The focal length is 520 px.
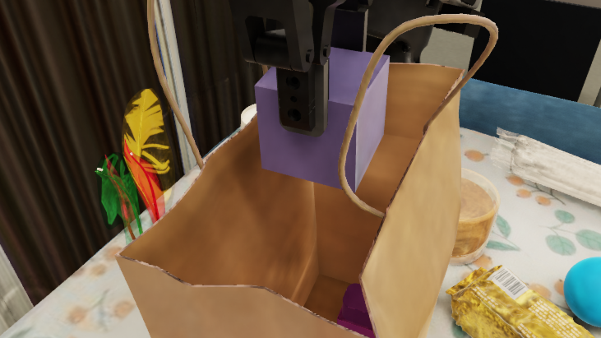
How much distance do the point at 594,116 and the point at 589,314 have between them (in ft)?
1.266

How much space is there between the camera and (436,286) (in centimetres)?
26.9

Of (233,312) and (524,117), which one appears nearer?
(233,312)

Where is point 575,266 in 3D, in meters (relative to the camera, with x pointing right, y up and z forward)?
(0.251, -0.089, 0.466)

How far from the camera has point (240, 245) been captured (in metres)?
0.314

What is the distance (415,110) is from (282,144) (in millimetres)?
141

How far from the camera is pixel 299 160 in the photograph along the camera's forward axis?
0.841 feet

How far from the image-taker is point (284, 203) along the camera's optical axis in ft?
1.189

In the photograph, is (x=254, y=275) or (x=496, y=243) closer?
(x=254, y=275)

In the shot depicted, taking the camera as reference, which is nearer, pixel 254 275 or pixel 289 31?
pixel 289 31

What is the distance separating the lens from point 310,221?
1.389 feet

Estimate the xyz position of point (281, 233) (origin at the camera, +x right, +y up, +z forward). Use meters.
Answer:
(-0.013, -0.046, 0.366)

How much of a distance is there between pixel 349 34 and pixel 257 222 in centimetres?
13.2

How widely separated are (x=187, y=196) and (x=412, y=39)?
0.310m

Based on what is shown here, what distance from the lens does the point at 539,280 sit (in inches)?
20.13

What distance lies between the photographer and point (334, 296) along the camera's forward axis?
49.9 cm

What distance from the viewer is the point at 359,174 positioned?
0.255 metres
